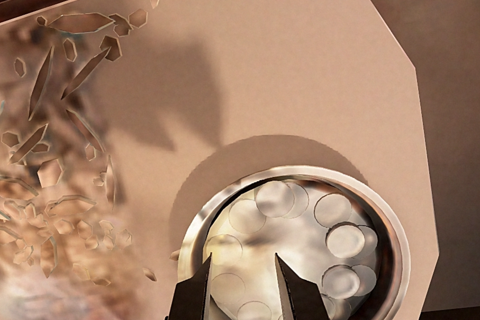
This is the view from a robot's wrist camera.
Question: Find the gripper displacement, left-right and up-down in the camera view, that aligns it with the coin at (281, 202).
Answer: Right by 2.6 cm and up by 0.2 cm.

Question: to point at the brown pointed flake at (16, 189) how must the gripper move in left right and up down
Answer: Left by 15.2 cm and up by 0.3 cm.

Question: how to center the jaws on the spot at (59, 166)? left or right, up or down, how much
Answer: Left by 12.1 cm and up by 2.0 cm.

Question: Check whether the spot at (202, 248) lies right of the TCP.
Answer: No.

Question: How far must I push the gripper forward so the fingertips line up with the brown pointed flake at (16, 189)?
Answer: 7.7 cm.

Question: Along the approach vector, what's the offset from the TCP to the coin at (281, 202)?
Answer: 6.0 cm.

Question: Tell me how much farther the gripper must advance to line up with the spot at (202, 248).
Answer: 7.3 cm.

Question: i need the depth for the spot at (59, 166)
Answer: 24.2 cm.

